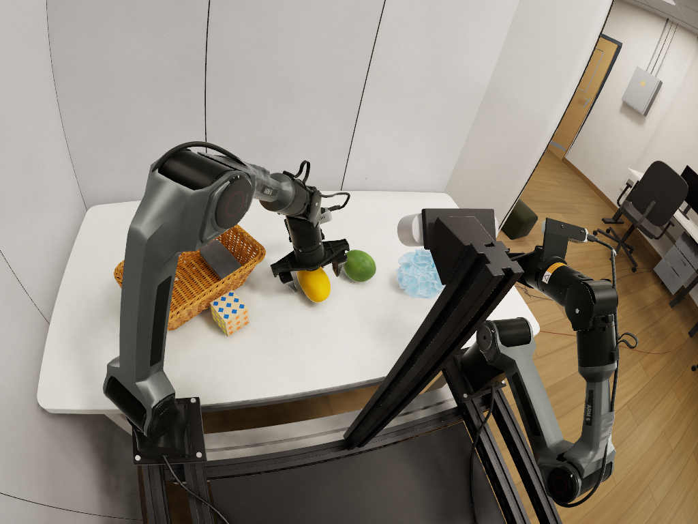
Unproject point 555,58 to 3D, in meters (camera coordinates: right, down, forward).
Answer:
(0.684, -0.672, 0.825)

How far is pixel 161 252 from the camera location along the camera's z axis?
0.28m

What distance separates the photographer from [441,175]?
1.11 metres

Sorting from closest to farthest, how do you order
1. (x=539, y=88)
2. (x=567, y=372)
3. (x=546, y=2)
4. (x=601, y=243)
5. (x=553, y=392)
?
(x=601, y=243) < (x=546, y=2) < (x=539, y=88) < (x=553, y=392) < (x=567, y=372)

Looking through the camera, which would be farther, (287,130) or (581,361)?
(287,130)

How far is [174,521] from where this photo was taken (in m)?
0.83

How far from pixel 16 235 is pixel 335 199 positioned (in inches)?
33.66

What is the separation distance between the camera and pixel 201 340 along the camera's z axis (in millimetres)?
607

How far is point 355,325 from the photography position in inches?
27.89

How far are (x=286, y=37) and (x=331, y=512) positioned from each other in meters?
0.95

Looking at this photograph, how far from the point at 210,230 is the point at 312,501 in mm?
445

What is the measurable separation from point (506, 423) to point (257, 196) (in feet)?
2.01

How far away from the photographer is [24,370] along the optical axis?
0.42m

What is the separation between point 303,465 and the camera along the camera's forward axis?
506 millimetres

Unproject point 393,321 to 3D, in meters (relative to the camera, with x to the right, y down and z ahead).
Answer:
(0.099, 0.131, 0.737)

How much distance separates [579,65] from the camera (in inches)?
33.59

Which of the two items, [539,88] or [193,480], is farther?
[539,88]
